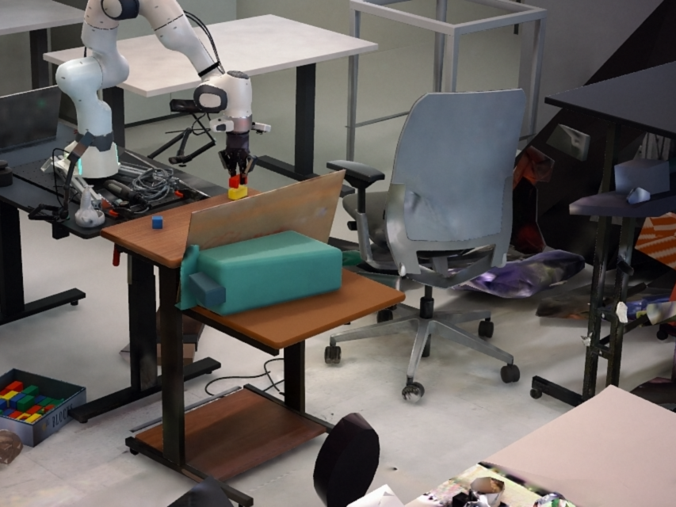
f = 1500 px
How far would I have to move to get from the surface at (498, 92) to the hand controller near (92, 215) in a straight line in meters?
1.36
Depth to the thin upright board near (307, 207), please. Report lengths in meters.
4.55
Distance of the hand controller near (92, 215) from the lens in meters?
4.62
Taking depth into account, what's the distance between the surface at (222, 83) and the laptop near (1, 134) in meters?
1.02
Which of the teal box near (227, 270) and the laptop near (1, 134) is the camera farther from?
laptop
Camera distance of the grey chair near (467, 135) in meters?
4.90
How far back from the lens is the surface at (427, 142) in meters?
4.89
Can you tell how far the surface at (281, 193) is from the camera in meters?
4.43
